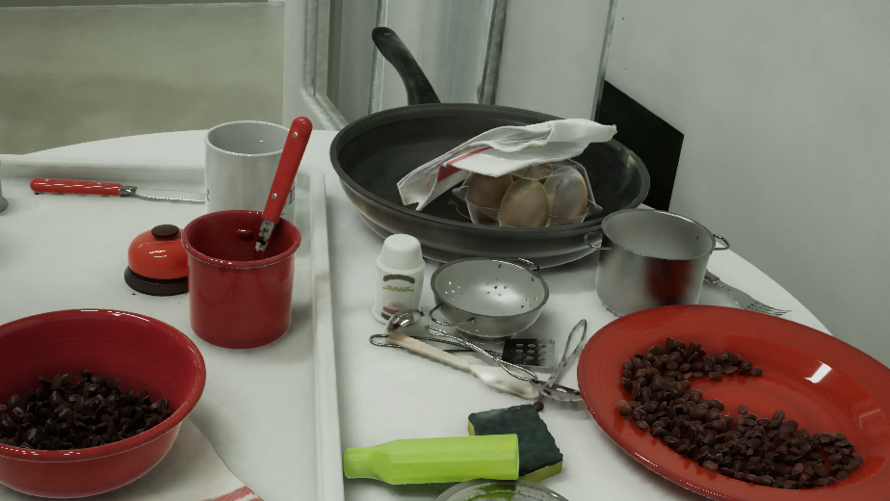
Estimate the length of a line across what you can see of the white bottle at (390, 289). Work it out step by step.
Real size ≈ 3.8 cm
Opposite edges: (374, 288), (421, 292)
Size in pixels = √((421 − 374)² + (292 − 288)²) = 47 px
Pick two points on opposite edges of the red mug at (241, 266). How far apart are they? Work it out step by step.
Real size ≈ 11.4 cm
Opposite edges: (241, 210), (241, 349)
Size in pixels = 349 − 210 = 139 px
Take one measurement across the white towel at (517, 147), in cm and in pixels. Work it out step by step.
Real size ≈ 20.2 cm
Opposite edges: (398, 189), (594, 121)
Size in pixels = √((594 − 398)² + (189 − 121)²) = 207 px
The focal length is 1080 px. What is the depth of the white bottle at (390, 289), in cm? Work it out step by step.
Depth = focal length × real size / size in pixels = 1080 × 3.8 / 47 = 87.3 cm
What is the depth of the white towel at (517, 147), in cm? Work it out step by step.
Depth = focal length × real size / size in pixels = 1080 × 20.2 / 207 = 105.4 cm
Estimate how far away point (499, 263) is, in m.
0.911
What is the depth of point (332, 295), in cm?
92.2
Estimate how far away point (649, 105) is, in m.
1.373
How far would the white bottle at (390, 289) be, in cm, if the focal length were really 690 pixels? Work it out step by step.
Depth = focal length × real size / size in pixels = 690 × 3.8 / 47 = 55.8 cm
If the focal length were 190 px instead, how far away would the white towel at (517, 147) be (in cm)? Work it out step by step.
Depth = focal length × real size / size in pixels = 190 × 20.2 / 207 = 18.5 cm
